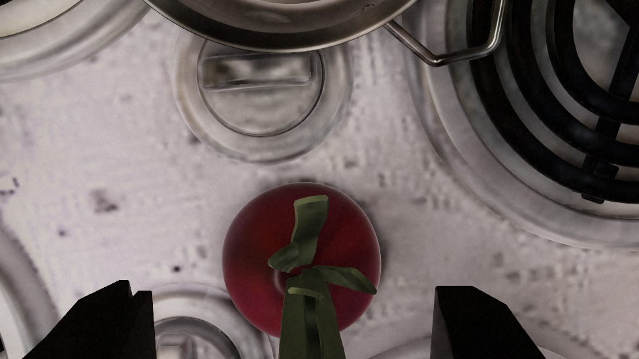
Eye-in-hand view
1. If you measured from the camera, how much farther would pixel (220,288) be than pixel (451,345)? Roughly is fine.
The depth gap between pixel (451,345) and the farther pixel (220,288) is 9 centimetres.
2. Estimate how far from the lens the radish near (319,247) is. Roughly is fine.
From the viewpoint of this photo, the radish near (319,247) is 18 centimetres away.
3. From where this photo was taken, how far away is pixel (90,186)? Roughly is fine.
From where the picture was taken, pixel (90,186) is about 19 centimetres away.
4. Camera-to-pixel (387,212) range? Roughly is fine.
The distance between the lens and pixel (387,212) is 19 centimetres.
